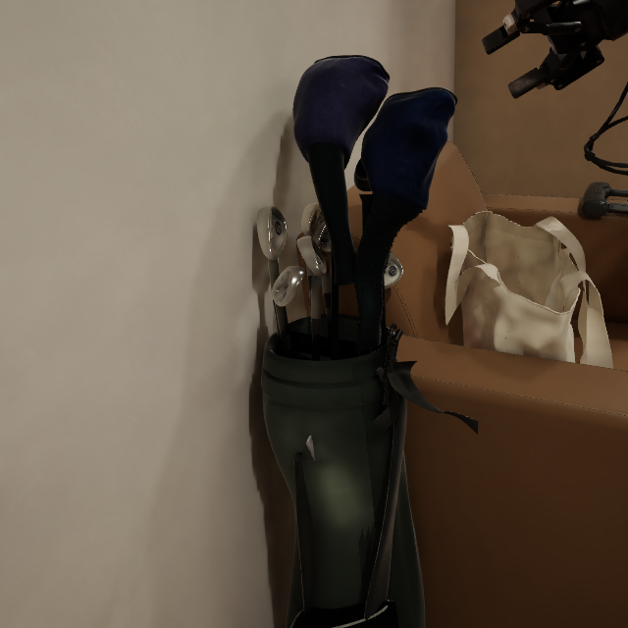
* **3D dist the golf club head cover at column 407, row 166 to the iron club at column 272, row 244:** 20 centimetres
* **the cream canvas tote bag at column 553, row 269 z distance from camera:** 97 centimetres
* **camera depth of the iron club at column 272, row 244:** 75 centimetres
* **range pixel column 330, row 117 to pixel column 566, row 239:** 46 centimetres
